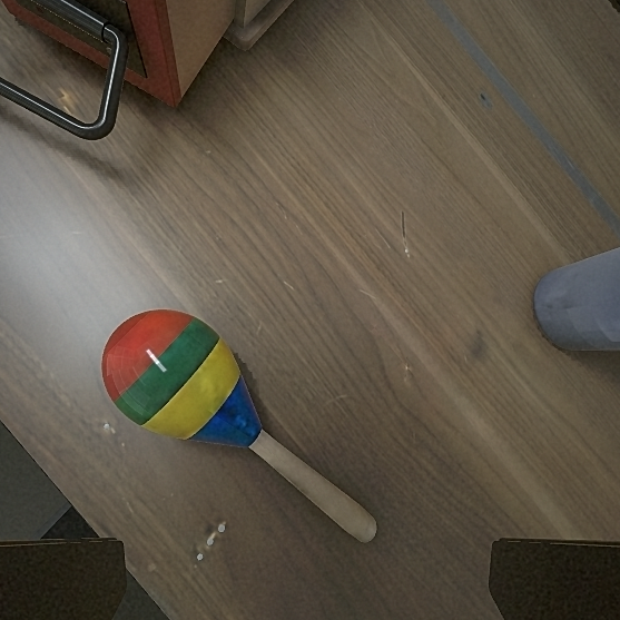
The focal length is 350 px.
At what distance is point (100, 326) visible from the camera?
202 millimetres

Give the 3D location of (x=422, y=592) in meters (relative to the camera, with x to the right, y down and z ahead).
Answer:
(0.073, 0.183, 0.234)

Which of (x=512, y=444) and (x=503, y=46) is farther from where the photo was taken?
(x=503, y=46)

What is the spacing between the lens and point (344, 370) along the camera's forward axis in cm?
24.2

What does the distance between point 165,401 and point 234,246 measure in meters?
0.115

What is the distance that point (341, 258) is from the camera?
0.835 feet

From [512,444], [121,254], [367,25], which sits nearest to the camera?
[121,254]

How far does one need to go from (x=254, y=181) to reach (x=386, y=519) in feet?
0.809

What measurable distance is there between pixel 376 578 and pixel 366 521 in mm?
45

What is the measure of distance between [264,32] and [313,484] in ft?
1.078

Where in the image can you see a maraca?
(202, 377)

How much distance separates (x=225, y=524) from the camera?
0.206 m

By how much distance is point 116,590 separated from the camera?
0.224 ft

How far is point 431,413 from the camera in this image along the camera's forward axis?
25.6 cm

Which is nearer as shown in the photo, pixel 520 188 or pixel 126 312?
pixel 126 312

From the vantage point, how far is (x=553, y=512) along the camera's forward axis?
27.2 centimetres

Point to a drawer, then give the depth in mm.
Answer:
[166,3], 165 mm

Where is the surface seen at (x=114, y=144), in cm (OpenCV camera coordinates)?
(-12.8, -10.9, 22.0)

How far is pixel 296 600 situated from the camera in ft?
0.692
